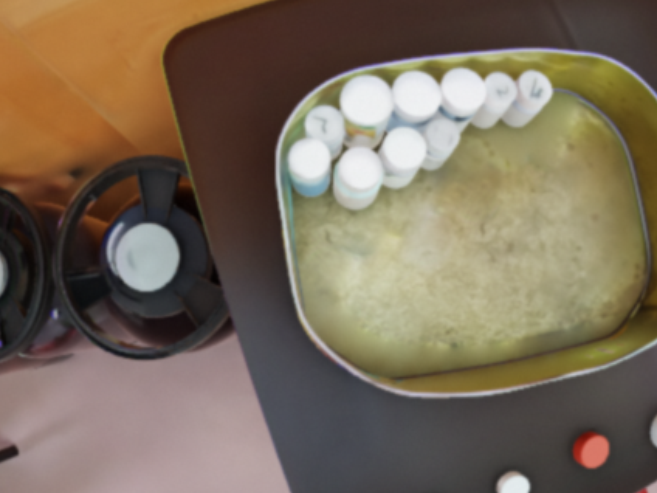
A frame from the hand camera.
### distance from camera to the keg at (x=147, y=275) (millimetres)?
Its depth is about 531 mm.

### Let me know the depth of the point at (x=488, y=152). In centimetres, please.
Estimated at 37.1 cm.

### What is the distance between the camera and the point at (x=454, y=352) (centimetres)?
Somewhere near 35.1 cm.

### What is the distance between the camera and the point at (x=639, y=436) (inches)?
Its depth is about 13.7 in.

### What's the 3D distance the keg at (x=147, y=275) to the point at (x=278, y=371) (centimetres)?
It comes to 24.9 cm.

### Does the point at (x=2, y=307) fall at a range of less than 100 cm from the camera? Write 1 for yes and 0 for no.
1

